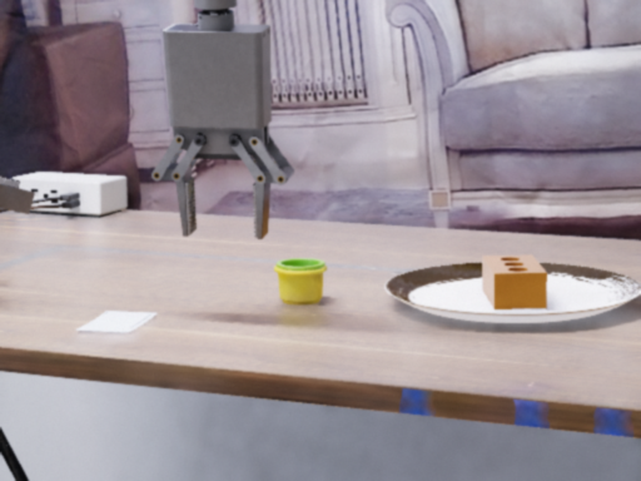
* **the white plate located at <600, 294> observed depth:** 6.1 feet
* **the green cup located at <294, 264> vs the spot at <132, 412> farther:** The spot at <132, 412>
* **the orange brick located at <517, 286> camera range:** 5.9 feet
* **depth difference (the spot at <625, 477> farther than the white card located at <127, 322>):** 3.9 feet
* **estimated depth of the yellow cup located at <307, 289>:** 6.0 feet
* **the spot at <502, 15> camera range:** 7.3 feet
* **depth of the spot at <261, 191>:** 5.7 feet
